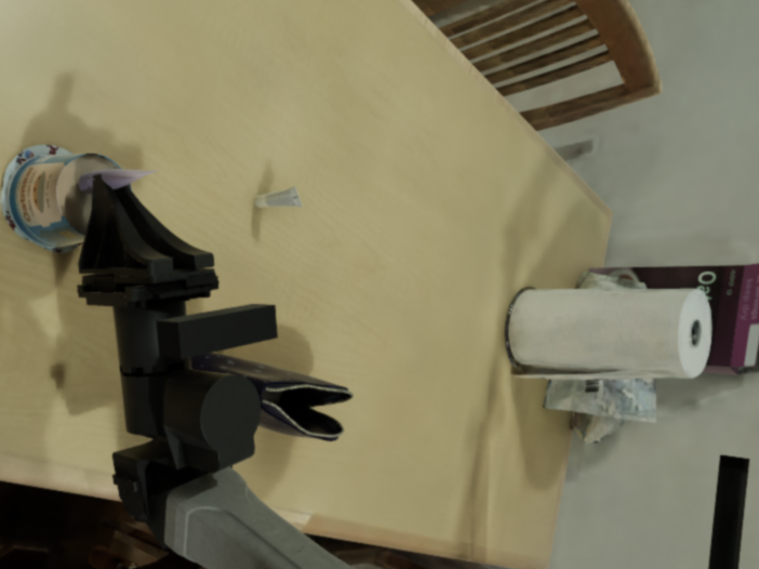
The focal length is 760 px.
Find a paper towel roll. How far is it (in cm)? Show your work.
Pixel: (612, 328)
Opposite edges: (609, 288), (609, 379)
Apparent span = 379 - 288 = 91 px
Actual span ≈ 14.5 cm
Depth = focal length · actual span / apparent span = 760 · 14.5 / 91 = 121.1 cm
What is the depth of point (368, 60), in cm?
101.6
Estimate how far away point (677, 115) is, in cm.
155.2
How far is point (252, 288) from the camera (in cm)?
89.2
